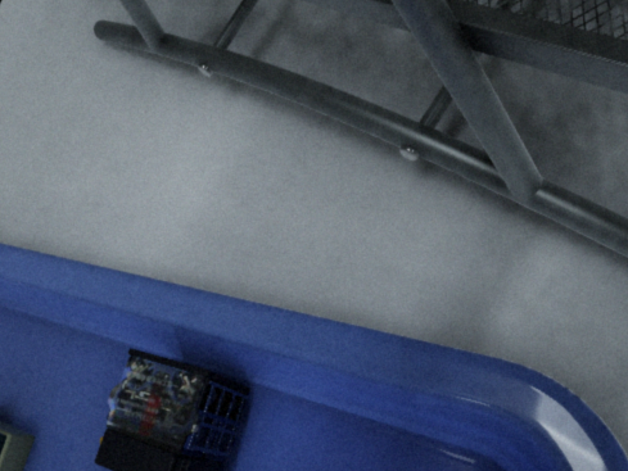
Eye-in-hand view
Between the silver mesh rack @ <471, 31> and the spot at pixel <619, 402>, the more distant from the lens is the spot at pixel <619, 402>.
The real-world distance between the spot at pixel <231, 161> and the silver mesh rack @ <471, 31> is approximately 13.2 cm.
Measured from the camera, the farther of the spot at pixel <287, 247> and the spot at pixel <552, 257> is the spot at pixel <287, 247>.
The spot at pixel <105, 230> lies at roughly 26.4 cm from the camera.
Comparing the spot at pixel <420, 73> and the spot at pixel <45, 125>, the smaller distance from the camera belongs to the spot at pixel <420, 73>.
